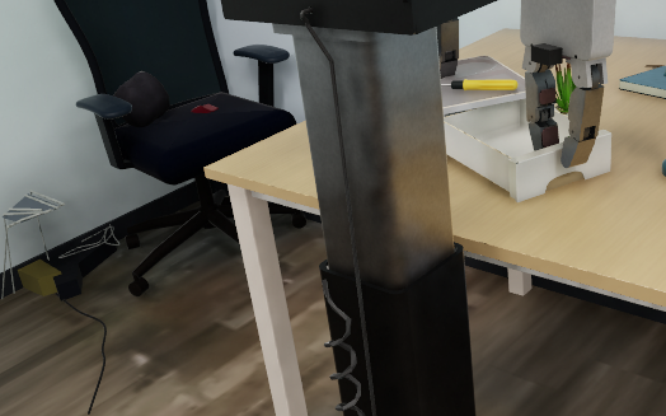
how much further back is the spot at pixel (502, 293) compared to the yellow handled screwdriver @ (465, 85)
(Unit: feet) No need to be exact. Tell me briefly.
Answer: Around 3 ft, I think.
distance from camera to the spot at pixel (210, 316)? (Unit: feet) No need to be exact. Tell me briefly.
Answer: 8 ft from the camera.
I'd like the distance from the camera to the spot at pixel (517, 163). (Unit: feet) No need to be exact. Tell me briefly.
Answer: Looks like 4 ft.
